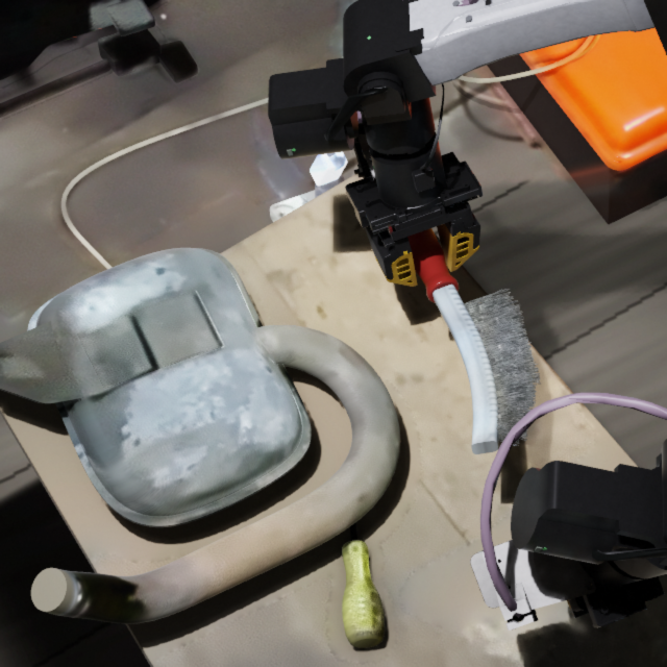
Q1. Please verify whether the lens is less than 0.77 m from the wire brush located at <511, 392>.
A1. nope

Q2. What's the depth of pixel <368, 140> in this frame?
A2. 1.52 m

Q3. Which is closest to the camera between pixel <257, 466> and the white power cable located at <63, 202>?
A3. pixel <257, 466>

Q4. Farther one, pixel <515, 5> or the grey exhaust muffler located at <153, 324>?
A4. the grey exhaust muffler located at <153, 324>

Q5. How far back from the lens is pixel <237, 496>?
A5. 1.57 m

